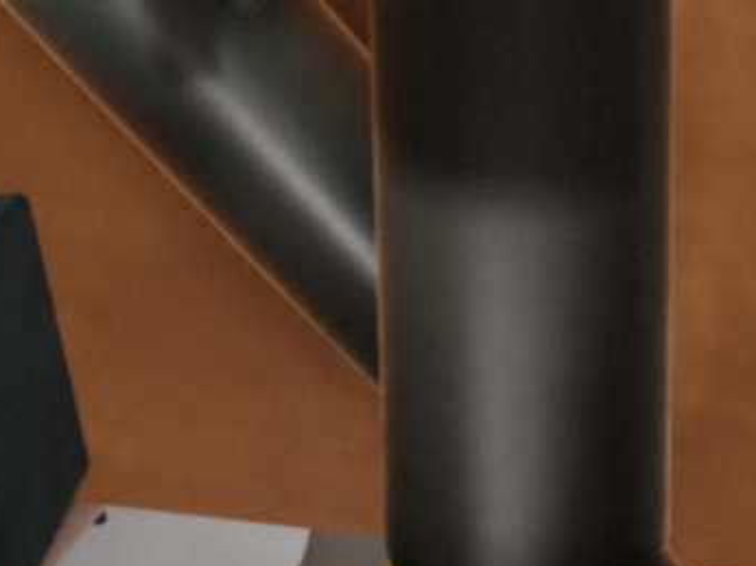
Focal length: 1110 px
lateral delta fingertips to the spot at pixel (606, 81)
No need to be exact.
Close to 1 centimeter right.
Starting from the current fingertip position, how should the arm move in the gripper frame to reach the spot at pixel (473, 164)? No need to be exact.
It needs 0 centimeters right, 1 centimeter up and 1 centimeter forward.
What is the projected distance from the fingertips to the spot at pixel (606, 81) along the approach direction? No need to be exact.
Estimated 1 centimeter.
